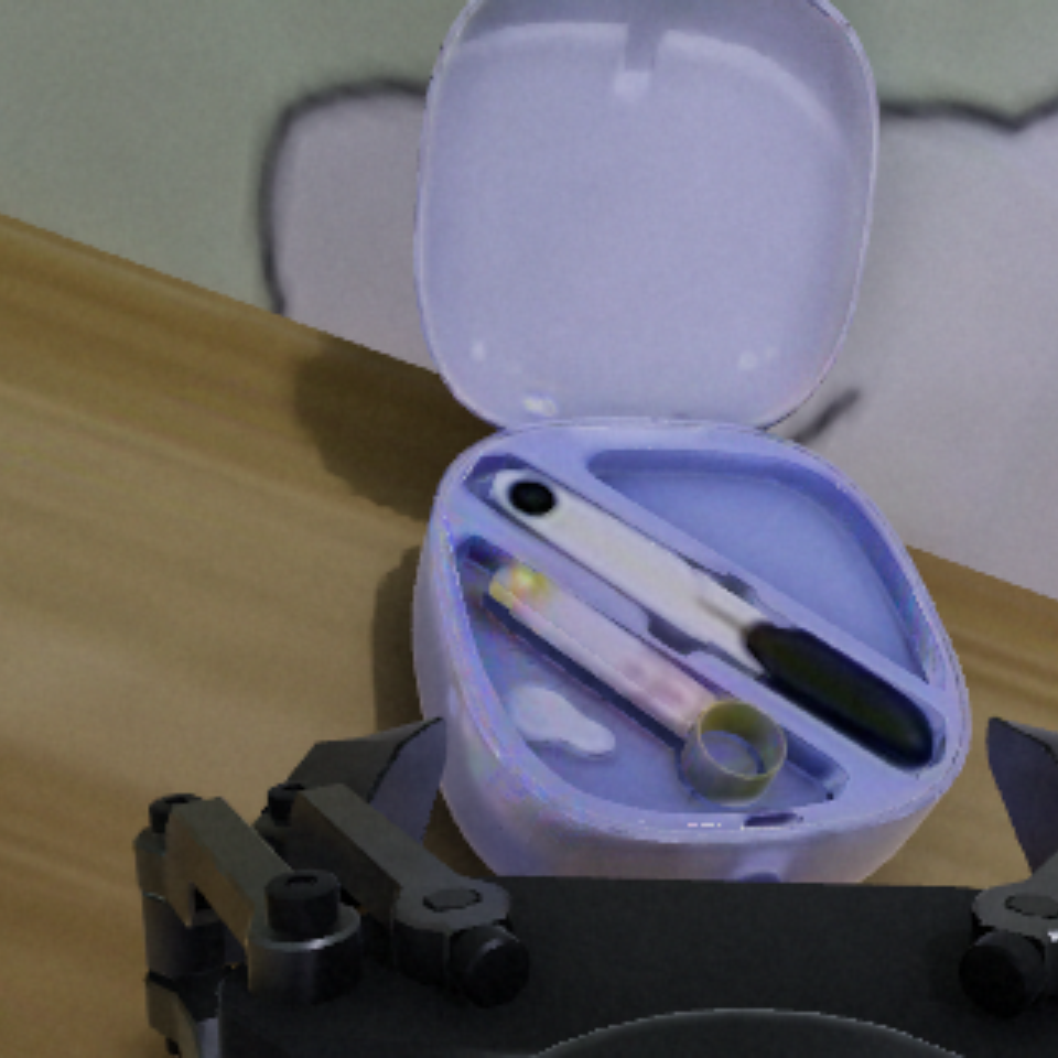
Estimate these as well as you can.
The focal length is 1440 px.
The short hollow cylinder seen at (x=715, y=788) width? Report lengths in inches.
About 0.8 in.

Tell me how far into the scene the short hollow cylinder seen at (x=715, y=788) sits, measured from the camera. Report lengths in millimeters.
Looks like 296 mm.

